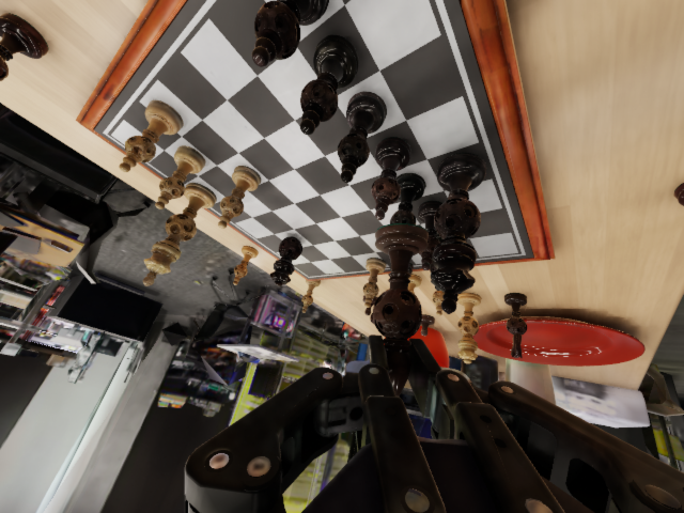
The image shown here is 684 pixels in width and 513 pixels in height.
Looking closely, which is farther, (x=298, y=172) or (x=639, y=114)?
(x=298, y=172)

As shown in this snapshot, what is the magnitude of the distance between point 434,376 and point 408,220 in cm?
14.0

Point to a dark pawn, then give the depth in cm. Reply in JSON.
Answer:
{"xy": [331, 73], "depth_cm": 17.2}

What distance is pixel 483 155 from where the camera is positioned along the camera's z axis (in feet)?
0.73

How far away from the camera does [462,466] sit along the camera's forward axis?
0.08 metres

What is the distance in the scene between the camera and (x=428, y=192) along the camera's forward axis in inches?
10.63

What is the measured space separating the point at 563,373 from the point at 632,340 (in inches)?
14.46

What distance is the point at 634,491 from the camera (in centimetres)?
7.0

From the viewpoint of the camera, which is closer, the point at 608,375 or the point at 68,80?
the point at 68,80

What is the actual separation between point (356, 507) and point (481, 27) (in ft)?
0.69

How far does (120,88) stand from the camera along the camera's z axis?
24.7 cm

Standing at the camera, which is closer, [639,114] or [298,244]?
[639,114]

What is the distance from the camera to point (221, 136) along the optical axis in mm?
268

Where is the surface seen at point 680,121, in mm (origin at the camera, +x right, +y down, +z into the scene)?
(219, -88, 190)

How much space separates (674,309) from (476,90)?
432 mm

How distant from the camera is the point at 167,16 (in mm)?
188

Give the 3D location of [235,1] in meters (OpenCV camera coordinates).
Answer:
(-0.062, -0.149, 0.171)

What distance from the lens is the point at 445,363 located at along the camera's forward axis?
62.8 cm
